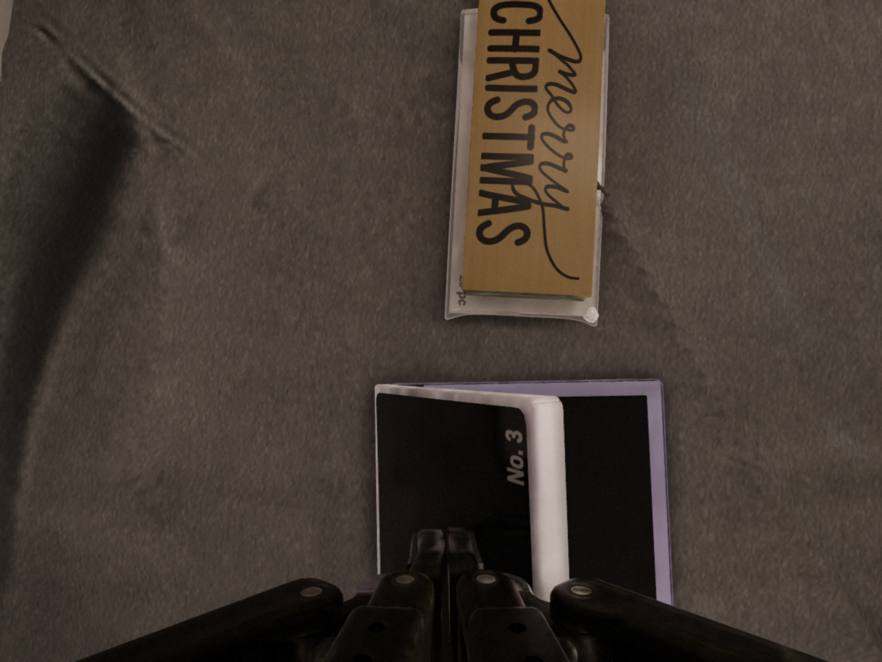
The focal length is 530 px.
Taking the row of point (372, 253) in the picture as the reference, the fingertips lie below it.
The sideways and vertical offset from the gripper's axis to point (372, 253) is 3 centimetres to the left and 11 centimetres up.
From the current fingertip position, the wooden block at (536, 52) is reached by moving 4 centimetres to the right, 18 centimetres up and 5 centimetres forward.
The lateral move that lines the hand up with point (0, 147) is 21 centimetres to the left.
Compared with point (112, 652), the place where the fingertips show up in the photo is higher.
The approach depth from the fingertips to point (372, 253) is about 9 centimetres.
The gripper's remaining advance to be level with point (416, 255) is 9 centimetres.
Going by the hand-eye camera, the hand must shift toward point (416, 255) up.
